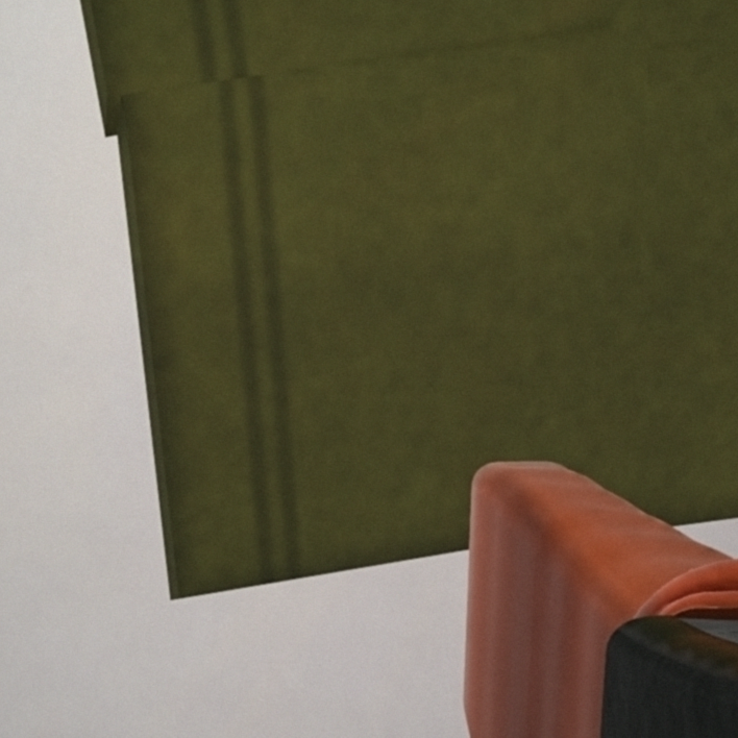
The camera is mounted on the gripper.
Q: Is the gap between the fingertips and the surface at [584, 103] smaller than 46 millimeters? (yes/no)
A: No
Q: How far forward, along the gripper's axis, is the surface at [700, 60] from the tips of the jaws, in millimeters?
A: 86 millimeters
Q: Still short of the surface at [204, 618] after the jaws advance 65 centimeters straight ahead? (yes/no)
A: No
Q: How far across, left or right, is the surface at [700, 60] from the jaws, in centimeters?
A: Right 7 centimeters
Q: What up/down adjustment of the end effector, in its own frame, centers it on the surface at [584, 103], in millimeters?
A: Up 36 millimeters
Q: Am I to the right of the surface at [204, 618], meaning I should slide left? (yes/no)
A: Yes
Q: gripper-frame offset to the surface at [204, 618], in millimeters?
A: Left 16 millimeters / down 189 millimeters / forward 384 millimeters
